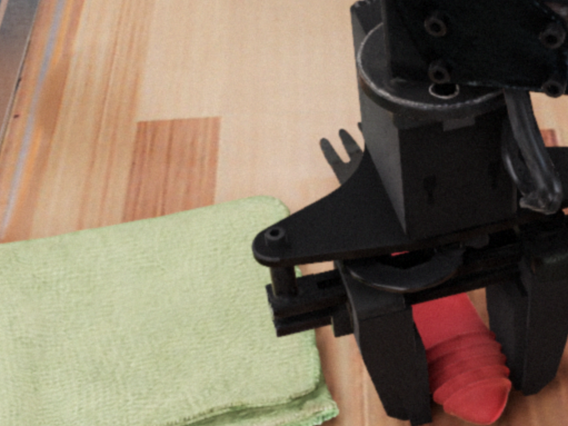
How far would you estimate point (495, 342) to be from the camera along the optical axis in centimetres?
37.7

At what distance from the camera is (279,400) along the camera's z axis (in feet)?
1.22

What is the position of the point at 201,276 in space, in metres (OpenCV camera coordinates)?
(-0.025, 0.019, 0.419)

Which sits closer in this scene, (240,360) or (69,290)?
(240,360)

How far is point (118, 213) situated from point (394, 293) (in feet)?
0.48

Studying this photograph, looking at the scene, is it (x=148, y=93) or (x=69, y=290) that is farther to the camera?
(x=148, y=93)

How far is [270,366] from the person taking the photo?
382 millimetres

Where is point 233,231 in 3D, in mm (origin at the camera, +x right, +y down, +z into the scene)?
(-16, 6, 434)

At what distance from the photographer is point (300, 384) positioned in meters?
0.37

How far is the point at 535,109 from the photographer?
0.49 m

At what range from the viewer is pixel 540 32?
27.6cm

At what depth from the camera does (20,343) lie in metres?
0.40

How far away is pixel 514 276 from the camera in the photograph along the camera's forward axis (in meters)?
0.36

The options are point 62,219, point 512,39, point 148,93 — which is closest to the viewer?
point 512,39

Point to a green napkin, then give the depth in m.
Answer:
(80, 320), 0.409 m

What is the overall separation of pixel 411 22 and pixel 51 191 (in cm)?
21.8

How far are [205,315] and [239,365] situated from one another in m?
0.03

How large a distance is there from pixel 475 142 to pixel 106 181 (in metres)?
0.19
